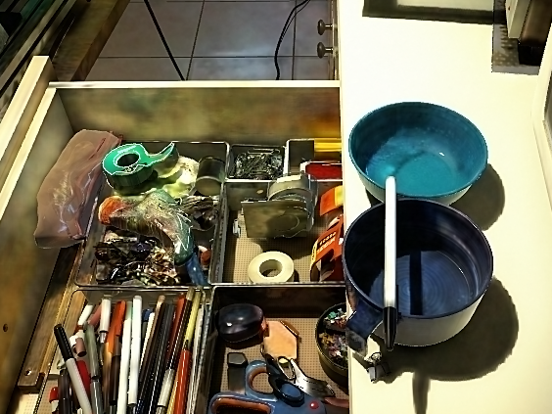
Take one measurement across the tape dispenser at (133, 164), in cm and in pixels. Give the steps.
Physical size: about 9.0 cm
Edges: (104, 174), (177, 150)
Size in pixels = sqrt((177 - 104)^2 + (174 - 150)^2) = 77 px
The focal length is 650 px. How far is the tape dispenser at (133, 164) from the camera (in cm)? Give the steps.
Distance from the camera = focal length * physical size / size in pixels = 650 * 9.0 / 77 = 76.0 cm
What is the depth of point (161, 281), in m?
0.729
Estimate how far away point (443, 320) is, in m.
0.434
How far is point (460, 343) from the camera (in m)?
0.472
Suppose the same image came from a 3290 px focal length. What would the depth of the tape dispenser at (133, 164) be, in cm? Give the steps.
Distance from the camera = focal length * physical size / size in pixels = 3290 * 9.0 / 77 = 384.5 cm
